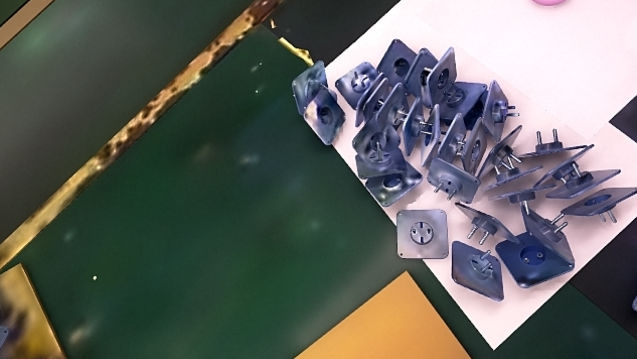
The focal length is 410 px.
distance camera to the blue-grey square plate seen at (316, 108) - 58.6 centimetres
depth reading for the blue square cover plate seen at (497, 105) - 53.0 centimetres
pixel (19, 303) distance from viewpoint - 66.6 centimetres
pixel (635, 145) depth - 51.7 centimetres
